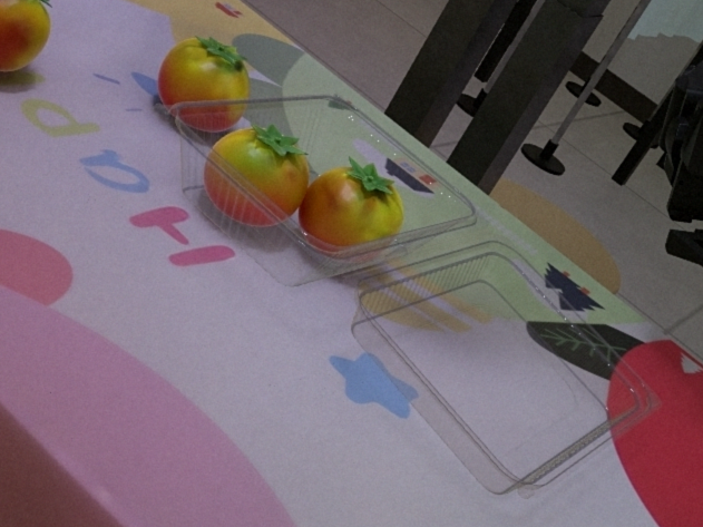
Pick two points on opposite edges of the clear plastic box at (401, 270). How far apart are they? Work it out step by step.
Physical span ~ 34.9 cm
Edges: (225, 99), (593, 456)
Apparent span = sqrt((593 - 225)**2 + (456 - 99)**2) = 513 px
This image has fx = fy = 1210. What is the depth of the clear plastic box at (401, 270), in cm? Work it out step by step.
Depth = focal length * physical span / apparent span = 1210 * 34.9 / 513 = 82.3 cm
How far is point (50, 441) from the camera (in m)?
0.568
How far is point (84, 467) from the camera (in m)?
0.563
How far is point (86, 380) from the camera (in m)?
0.615
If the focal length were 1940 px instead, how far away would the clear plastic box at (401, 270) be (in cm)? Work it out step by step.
Depth = focal length * physical span / apparent span = 1940 * 34.9 / 513 = 132.0 cm
